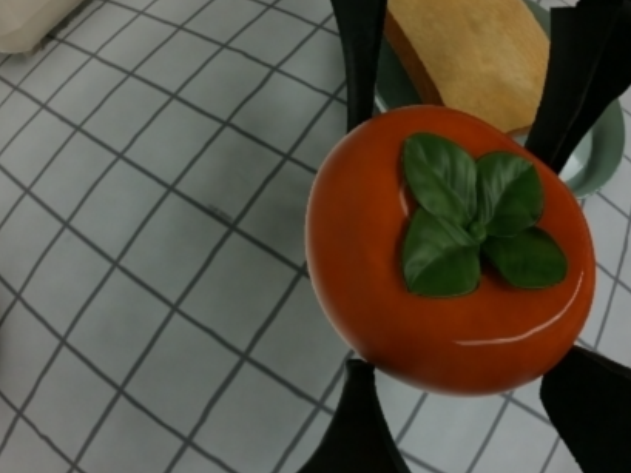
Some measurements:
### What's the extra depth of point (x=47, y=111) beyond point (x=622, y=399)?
0.142m

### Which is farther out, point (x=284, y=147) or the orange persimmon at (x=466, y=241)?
point (x=284, y=147)

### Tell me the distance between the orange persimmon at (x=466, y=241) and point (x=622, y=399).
0.057m

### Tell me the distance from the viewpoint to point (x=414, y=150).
0.099m

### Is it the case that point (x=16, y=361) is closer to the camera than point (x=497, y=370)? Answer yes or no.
no

